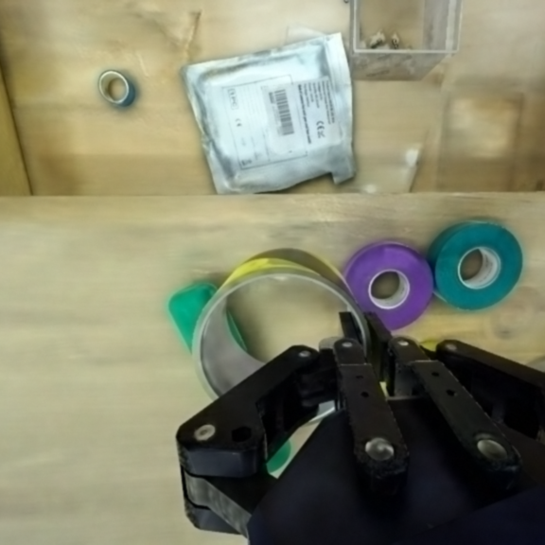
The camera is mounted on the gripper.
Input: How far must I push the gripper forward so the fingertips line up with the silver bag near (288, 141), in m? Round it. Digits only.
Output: 0.23
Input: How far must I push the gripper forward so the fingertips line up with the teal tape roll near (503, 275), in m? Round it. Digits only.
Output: 0.07
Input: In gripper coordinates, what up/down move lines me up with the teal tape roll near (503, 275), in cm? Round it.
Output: 1 up
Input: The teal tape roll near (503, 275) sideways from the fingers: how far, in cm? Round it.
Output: 13 right
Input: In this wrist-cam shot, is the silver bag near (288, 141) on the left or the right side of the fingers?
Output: left
